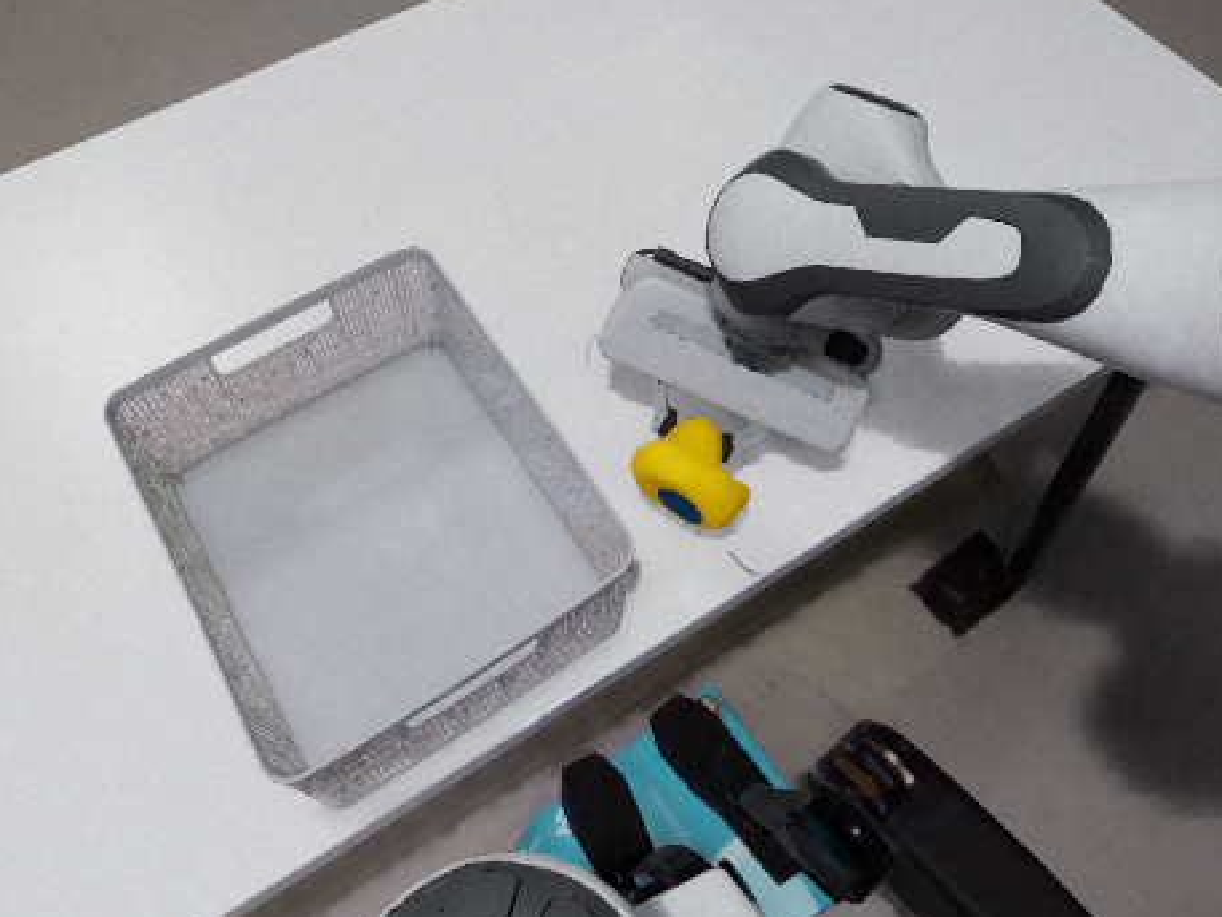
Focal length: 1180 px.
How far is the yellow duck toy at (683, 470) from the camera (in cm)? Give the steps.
Physical size: about 7.8 cm
Edges: (665, 436), (716, 529)
Apparent size = sqrt((716 - 665)^2 + (529 - 436)^2) = 106 px
Distance from the camera = focal length * physical size / apparent size = 1180 * 7.8 / 106 = 86.8 cm
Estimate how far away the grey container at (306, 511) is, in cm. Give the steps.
Physical size: about 35.7 cm
Edges: (267, 313), (482, 721)
Apparent size = sqrt((482 - 267)^2 + (721 - 313)^2) = 461 px
Distance from the camera = focal length * physical size / apparent size = 1180 * 35.7 / 461 = 91.4 cm
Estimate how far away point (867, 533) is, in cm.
176.0
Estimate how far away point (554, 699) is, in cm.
86.8
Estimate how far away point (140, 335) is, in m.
1.081
